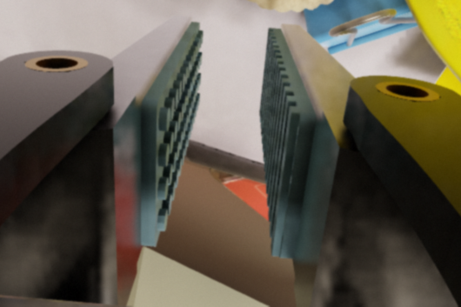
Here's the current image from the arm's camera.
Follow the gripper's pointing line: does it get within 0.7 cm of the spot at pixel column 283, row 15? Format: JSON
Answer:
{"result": false}
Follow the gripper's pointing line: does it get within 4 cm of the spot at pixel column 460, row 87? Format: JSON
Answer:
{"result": false}
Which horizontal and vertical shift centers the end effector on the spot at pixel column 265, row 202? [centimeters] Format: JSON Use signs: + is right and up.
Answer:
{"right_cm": 2.9, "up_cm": -21.6}
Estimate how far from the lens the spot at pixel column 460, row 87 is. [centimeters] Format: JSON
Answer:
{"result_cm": 14.6}
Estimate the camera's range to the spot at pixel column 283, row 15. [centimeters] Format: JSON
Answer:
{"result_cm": 16.2}
